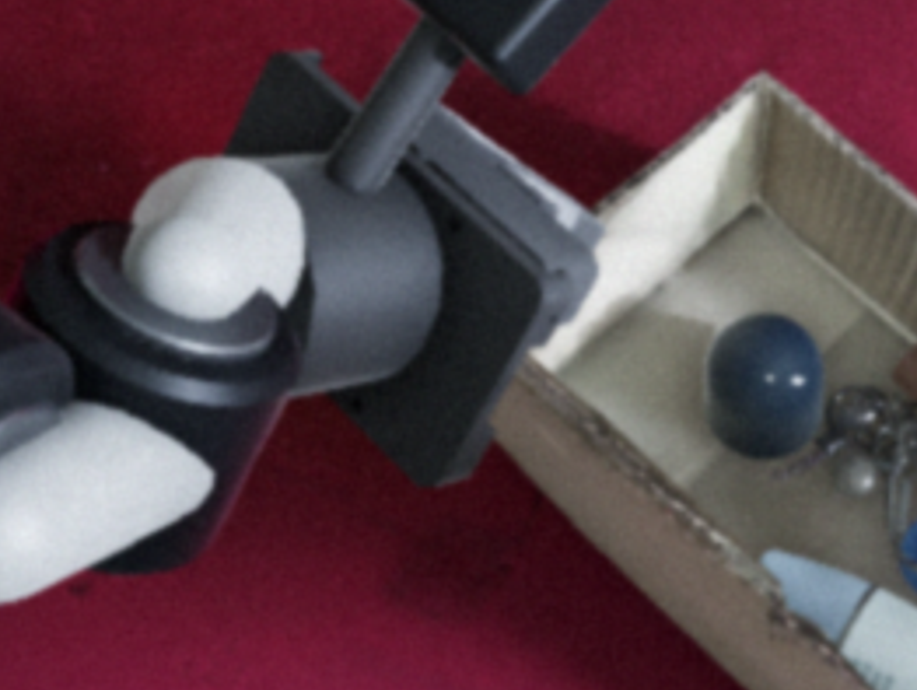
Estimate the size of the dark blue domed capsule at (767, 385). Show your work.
Real span ≈ 3.6 cm
Opposite edges: (703, 385), (826, 385)
Apparent span = 826 - 703 = 123 px
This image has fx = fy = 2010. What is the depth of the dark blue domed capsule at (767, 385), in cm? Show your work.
Depth = focal length × real span / apparent span = 2010 × 3.6 / 123 = 58.8 cm
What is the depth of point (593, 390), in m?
0.622
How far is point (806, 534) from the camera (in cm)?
59.8
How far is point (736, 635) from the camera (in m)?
0.558
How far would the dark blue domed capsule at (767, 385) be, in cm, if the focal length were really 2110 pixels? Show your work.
Depth = focal length × real span / apparent span = 2110 × 3.6 / 123 = 61.8 cm
